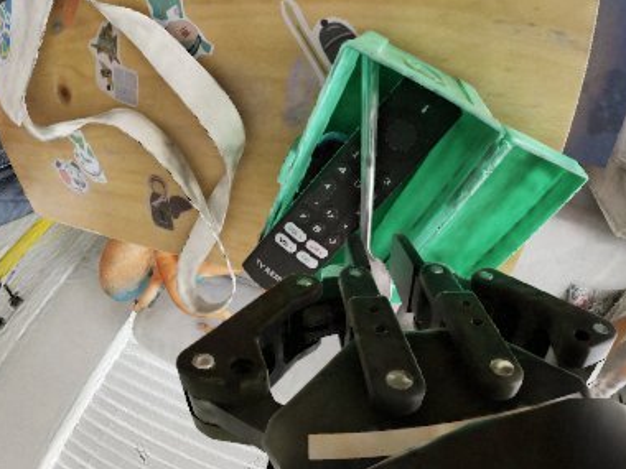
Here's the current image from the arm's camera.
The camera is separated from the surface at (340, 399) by 7.5 cm.
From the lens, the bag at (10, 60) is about 23.6 cm away.
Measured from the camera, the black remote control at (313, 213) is 19.5 cm away.
